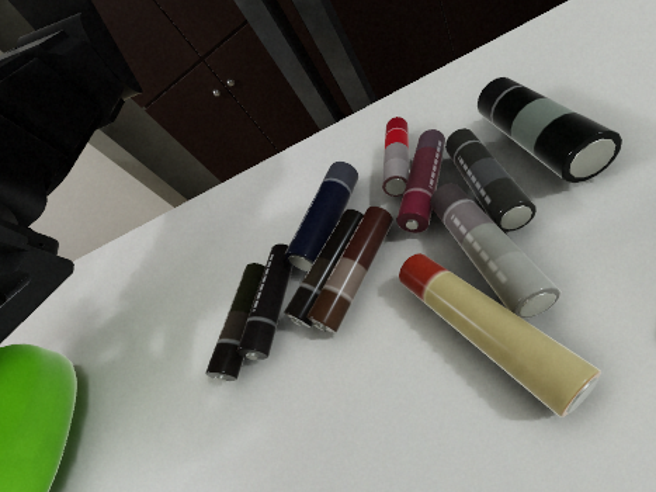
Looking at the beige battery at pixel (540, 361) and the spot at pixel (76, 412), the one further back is the spot at pixel (76, 412).
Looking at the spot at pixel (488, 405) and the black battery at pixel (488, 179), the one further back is the black battery at pixel (488, 179).
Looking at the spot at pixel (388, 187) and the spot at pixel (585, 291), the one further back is the spot at pixel (388, 187).
